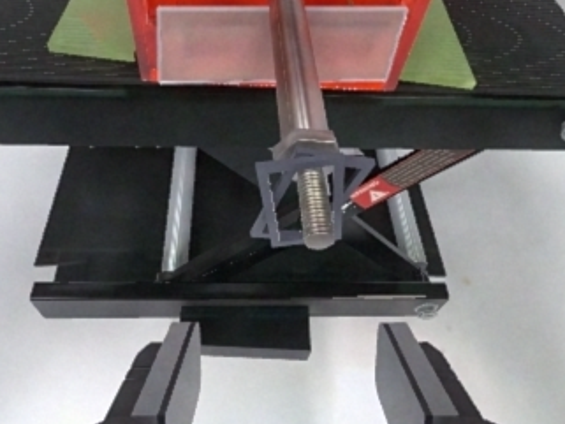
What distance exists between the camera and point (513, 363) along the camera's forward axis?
0.442 meters

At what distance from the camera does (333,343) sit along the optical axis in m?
0.432

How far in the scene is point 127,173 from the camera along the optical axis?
0.508 m

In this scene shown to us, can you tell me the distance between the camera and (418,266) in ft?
1.503

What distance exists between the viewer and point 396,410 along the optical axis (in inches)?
4.30

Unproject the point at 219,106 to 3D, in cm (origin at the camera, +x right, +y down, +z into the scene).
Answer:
(-3.1, -5.1, 21.8)

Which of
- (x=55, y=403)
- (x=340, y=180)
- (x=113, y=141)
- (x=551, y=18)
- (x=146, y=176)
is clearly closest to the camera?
(x=340, y=180)

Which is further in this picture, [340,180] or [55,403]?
[55,403]

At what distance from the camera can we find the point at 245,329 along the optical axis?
15.71 inches

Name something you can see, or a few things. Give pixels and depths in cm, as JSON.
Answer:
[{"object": "silver metal rod", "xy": [303, 76], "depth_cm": 12.8}]

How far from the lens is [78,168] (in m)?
0.504

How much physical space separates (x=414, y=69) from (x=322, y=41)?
6.9 cm

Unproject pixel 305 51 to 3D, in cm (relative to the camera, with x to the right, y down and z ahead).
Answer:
(0.7, -4.8, 13.5)

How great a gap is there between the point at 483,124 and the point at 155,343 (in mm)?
200

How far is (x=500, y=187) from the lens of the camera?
56.7 cm

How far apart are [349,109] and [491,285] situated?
346mm

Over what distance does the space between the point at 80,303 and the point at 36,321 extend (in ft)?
0.191

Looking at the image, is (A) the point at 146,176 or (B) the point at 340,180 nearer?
(B) the point at 340,180
